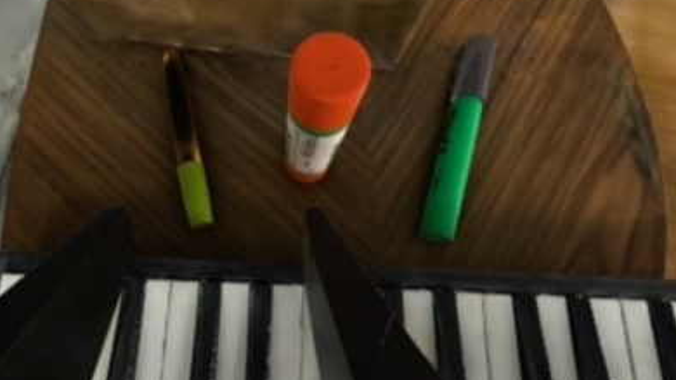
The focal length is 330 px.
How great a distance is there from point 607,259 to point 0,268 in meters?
0.31

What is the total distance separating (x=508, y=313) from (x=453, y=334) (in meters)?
0.03

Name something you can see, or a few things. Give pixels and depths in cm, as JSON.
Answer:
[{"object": "green highlighter", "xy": [453, 179], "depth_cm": 19.6}, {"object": "glue stick", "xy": [302, 153], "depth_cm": 15.0}]

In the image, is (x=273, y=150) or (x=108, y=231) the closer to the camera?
(x=108, y=231)

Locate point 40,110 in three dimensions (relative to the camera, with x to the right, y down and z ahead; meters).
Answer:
(-0.192, -0.051, 0.176)

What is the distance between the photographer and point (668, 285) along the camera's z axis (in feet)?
0.58

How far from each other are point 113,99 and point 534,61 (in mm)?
273

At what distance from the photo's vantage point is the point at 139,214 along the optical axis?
6.91 inches

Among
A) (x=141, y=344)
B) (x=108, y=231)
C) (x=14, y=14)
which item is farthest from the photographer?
(x=14, y=14)

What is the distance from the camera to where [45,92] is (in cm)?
17.9

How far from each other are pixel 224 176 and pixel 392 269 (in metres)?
0.11

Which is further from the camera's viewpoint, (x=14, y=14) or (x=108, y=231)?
(x=14, y=14)

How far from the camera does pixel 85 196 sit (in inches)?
6.74

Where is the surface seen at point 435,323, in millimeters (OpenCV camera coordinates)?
(36, 54, 152)

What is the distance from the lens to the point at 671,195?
1389 mm

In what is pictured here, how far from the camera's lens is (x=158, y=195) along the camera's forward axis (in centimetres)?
18.0

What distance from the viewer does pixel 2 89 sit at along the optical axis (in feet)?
1.35

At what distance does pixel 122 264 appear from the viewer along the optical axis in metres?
0.08
